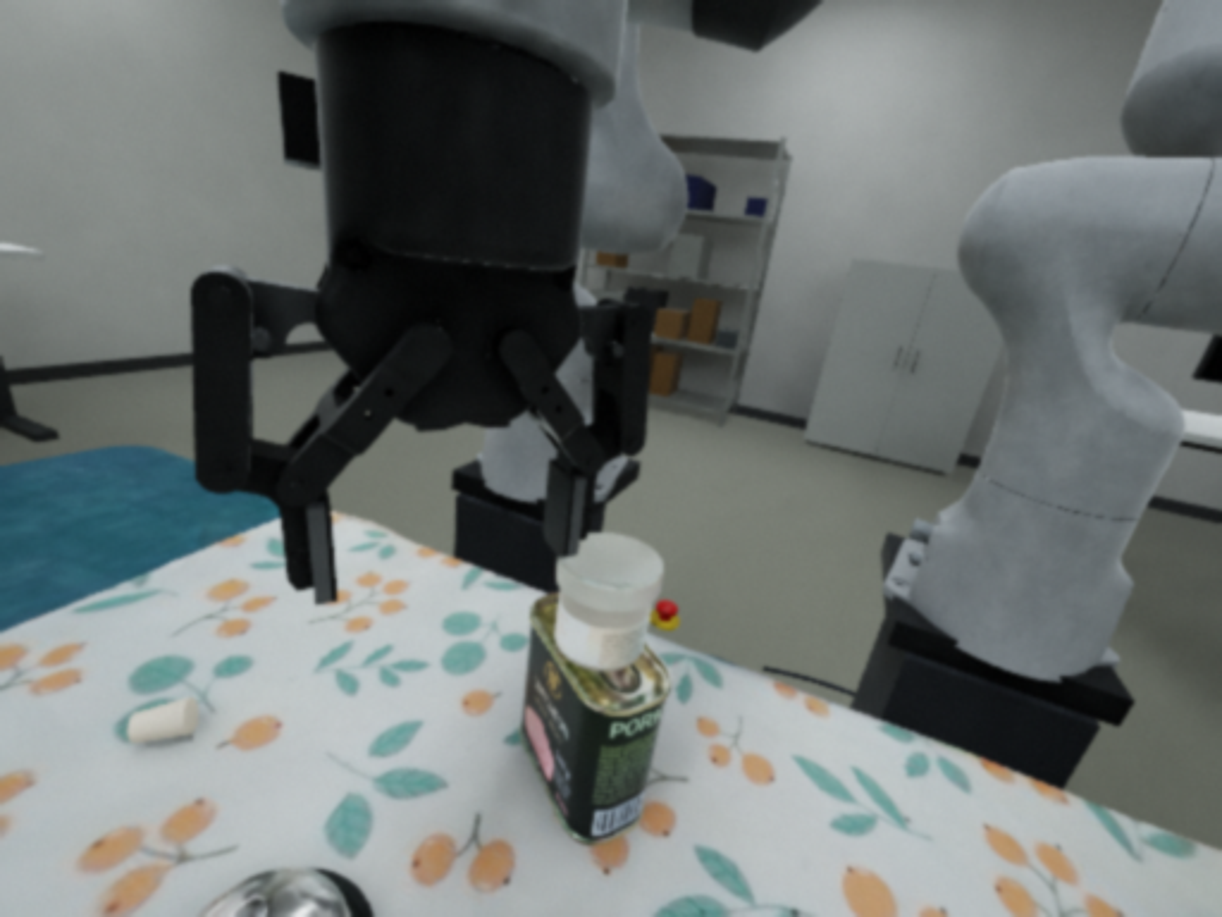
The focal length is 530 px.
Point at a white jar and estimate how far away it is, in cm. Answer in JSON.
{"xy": [609, 641], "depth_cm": 25.9}
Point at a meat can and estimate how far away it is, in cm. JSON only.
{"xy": [585, 774], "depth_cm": 26.4}
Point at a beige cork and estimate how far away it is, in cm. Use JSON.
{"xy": [139, 724], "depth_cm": 29.3}
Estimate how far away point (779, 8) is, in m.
0.198
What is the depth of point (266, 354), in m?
0.146
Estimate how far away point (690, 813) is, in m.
0.302
